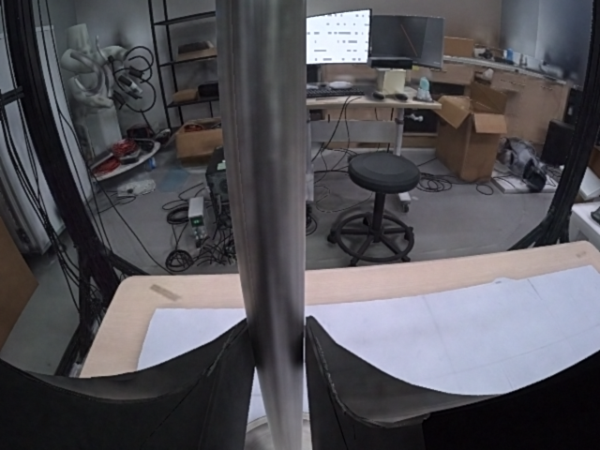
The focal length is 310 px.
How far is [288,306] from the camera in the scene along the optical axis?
8.4 cm

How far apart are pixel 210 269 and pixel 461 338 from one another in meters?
1.25

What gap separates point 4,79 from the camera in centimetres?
94.2

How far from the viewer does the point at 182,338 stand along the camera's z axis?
36.6 cm

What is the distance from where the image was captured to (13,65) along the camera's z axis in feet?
2.06

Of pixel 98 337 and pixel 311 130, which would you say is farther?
pixel 311 130

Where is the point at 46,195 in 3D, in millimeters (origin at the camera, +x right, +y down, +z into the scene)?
(-1501, -175, 1396)

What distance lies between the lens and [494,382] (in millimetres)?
282

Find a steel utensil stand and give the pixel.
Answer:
(273, 288)

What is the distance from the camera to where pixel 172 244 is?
1582 millimetres

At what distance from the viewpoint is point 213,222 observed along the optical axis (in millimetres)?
1732

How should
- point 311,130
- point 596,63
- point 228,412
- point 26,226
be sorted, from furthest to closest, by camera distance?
point 311,130 → point 26,226 → point 596,63 → point 228,412

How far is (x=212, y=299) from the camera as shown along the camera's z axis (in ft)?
1.47

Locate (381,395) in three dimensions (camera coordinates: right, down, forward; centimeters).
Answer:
(1.2, 2.6, 4.1)

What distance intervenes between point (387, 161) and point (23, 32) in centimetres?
148.5

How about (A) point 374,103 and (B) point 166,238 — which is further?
(B) point 166,238

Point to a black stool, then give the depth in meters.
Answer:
[382,169], 1.181 meters

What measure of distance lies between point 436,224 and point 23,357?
223.2 centimetres
